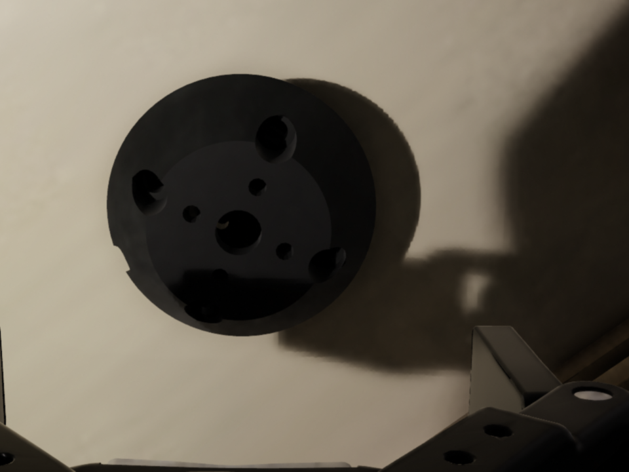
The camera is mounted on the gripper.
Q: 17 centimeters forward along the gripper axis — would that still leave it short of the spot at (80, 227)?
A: No.
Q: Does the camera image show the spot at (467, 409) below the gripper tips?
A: Yes.
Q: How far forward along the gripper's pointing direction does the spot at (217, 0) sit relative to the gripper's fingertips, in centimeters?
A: 12.2 centimeters.
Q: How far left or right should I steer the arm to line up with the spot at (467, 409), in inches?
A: Right by 3.0 inches.
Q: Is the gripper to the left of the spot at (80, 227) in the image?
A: No.
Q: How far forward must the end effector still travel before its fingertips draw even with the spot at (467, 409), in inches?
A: 5.0 inches.
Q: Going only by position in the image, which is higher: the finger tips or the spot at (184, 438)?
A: The finger tips.
